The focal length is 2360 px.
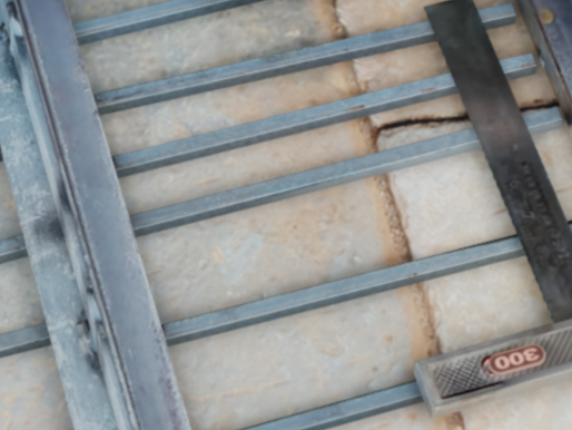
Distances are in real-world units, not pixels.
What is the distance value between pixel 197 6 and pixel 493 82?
0.673ft

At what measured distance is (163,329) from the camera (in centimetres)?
145.8

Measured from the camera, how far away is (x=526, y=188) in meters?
1.498

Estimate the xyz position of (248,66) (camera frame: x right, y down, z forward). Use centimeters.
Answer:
(-2.5, -9.8, 155.4)

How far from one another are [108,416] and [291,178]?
0.677 ft

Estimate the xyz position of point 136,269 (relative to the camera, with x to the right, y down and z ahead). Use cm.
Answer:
(-9.2, 3.3, 145.8)

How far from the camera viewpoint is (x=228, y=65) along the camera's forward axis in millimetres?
1555

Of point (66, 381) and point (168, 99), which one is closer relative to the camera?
point (66, 381)

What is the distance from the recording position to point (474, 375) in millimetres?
1424

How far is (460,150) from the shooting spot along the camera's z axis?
152.7 centimetres

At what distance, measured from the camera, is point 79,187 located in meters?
1.489

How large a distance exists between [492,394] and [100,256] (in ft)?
0.841

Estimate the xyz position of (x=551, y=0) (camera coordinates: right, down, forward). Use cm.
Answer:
(17.5, -14.1, 155.5)

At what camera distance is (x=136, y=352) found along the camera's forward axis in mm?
1431

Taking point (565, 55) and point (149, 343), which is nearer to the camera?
point (149, 343)

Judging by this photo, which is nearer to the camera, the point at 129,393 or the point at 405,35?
the point at 129,393

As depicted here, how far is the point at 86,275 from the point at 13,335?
0.066 metres

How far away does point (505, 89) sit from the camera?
1.538 m

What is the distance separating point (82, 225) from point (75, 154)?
53 millimetres

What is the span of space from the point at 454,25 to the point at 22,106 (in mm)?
290

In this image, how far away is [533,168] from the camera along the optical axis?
1.506 m
